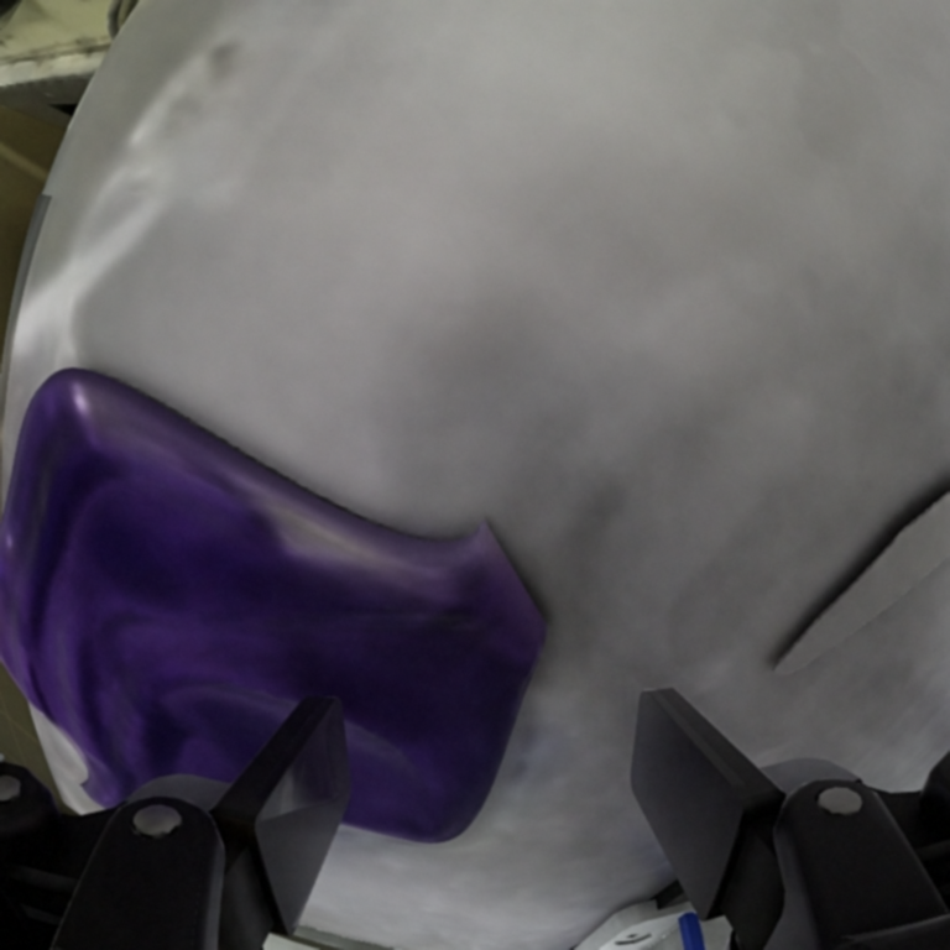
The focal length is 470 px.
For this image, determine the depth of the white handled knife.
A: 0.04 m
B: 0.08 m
B
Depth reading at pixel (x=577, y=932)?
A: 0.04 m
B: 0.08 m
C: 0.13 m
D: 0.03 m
C
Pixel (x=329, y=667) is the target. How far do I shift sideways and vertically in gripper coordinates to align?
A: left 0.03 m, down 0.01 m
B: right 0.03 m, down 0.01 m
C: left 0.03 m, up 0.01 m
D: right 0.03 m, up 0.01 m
C
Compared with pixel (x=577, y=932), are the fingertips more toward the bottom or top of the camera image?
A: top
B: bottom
A
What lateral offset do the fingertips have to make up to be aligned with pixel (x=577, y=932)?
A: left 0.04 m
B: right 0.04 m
B
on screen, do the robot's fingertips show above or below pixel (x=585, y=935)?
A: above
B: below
A
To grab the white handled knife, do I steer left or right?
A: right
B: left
A
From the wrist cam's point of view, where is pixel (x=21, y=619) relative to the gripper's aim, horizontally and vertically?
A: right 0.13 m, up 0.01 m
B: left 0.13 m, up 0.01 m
B
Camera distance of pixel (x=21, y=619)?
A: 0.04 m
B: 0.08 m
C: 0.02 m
B
